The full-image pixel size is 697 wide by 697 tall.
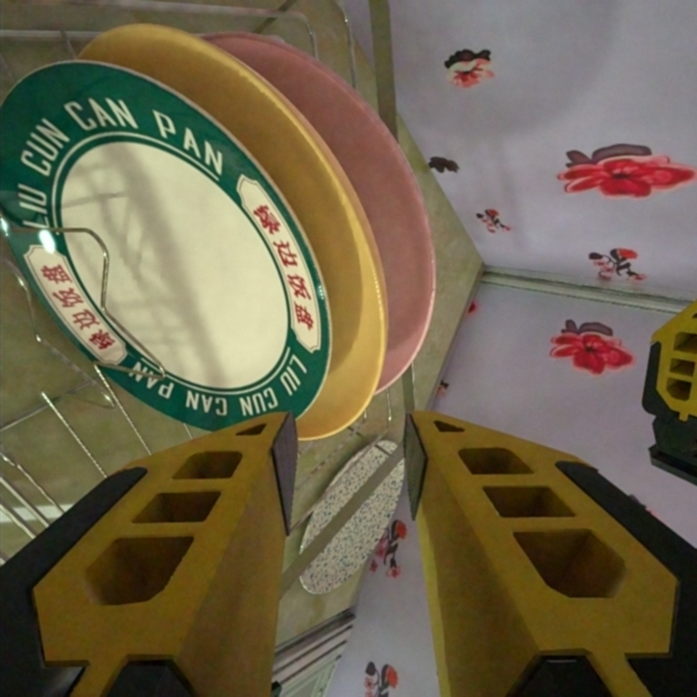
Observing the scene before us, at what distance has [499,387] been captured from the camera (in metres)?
0.69

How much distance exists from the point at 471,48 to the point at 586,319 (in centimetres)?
48.9

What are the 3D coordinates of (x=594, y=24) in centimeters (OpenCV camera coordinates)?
(17.8, -23.4, 26.6)

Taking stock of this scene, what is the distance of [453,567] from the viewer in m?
0.06

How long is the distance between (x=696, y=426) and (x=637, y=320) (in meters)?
0.53

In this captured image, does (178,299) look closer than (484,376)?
Yes

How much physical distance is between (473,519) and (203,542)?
36mm

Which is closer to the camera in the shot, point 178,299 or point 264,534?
point 264,534

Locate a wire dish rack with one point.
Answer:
(107,258)

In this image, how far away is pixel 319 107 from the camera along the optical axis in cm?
16.6

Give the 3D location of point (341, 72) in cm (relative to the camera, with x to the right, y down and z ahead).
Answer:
(-0.6, -25.8, 34.4)

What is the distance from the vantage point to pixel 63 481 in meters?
0.26

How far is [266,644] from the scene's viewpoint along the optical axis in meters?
0.07

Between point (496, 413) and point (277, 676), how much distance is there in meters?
0.55

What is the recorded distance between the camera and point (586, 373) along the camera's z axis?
617 millimetres

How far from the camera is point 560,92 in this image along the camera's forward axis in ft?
1.07

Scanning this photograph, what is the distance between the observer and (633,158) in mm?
363

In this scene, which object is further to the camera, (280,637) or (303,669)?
(303,669)
